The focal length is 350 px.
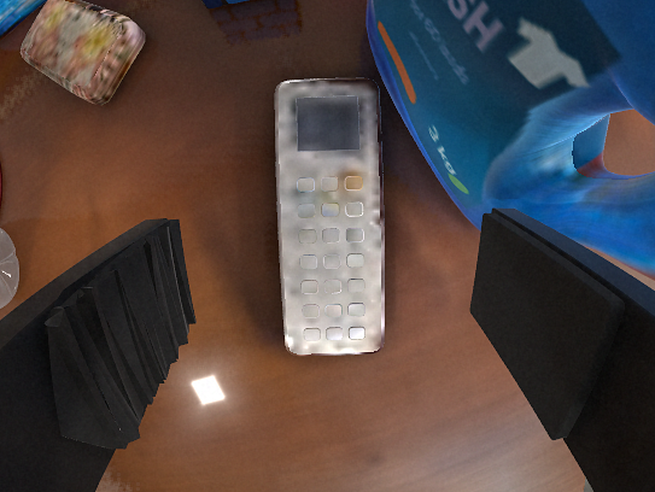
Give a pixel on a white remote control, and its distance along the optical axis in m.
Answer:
(310, 227), 0.161 m

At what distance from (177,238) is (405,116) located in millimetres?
120

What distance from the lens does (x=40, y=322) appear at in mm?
34

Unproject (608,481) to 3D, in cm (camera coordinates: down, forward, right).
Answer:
(3.3, 3.0, 4.0)

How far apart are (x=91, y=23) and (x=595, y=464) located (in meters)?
0.273

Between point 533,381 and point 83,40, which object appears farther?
point 83,40

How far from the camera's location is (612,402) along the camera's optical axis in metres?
0.034

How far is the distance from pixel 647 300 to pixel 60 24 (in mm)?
286

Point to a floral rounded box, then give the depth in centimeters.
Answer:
(98, 46), 14.8 centimeters

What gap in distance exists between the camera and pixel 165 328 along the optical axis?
0.221 feet

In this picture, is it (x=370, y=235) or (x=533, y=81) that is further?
(x=370, y=235)

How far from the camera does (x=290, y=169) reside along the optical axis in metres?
0.159

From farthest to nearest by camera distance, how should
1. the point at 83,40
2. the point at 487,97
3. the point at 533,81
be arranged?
the point at 83,40
the point at 487,97
the point at 533,81

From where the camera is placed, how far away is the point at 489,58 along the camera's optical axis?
8.0 centimetres

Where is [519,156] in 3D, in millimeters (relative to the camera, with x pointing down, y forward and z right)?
(-33, 108, 68)

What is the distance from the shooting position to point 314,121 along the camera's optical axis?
156mm

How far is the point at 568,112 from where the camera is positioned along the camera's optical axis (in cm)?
7.6

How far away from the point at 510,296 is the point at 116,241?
81 mm

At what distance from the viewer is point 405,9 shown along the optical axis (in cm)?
10.5
